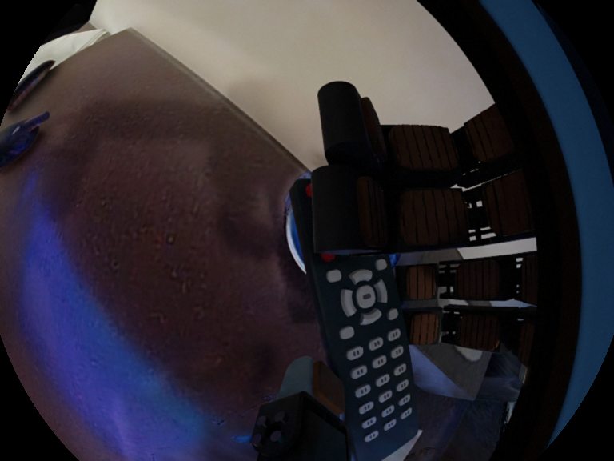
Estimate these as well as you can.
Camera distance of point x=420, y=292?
10.3 centimetres

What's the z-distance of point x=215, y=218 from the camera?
19.3 centimetres

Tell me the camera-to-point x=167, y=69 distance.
22.5 centimetres

